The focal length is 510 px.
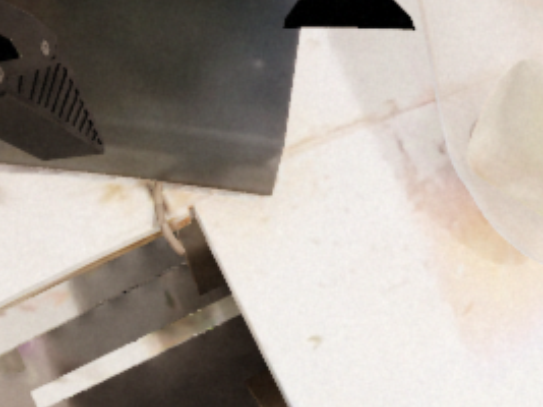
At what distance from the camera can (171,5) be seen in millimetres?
303

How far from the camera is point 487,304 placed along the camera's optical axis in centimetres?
33.2

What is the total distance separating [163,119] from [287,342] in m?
0.156

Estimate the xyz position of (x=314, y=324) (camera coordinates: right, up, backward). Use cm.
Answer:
(2.7, -7.6, -31.5)

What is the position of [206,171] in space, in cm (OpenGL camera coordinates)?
(-3.9, 1.9, -30.4)

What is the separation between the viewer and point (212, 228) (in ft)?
1.064

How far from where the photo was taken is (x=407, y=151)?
354 mm

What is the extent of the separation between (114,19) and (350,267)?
219 mm

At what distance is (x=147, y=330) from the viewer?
1.006 m

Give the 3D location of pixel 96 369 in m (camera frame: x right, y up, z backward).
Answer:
(-0.162, -0.149, -0.431)

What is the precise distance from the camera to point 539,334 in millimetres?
331

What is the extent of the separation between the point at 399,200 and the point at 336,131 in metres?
0.065

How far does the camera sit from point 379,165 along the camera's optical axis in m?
0.349

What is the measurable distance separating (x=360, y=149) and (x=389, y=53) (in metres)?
0.087

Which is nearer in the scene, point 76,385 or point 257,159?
point 257,159

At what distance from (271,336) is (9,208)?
0.196 m

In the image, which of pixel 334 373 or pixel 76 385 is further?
pixel 76 385

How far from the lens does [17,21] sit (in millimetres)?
124

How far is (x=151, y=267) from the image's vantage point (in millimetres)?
668

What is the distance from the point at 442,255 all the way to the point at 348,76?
14.5cm
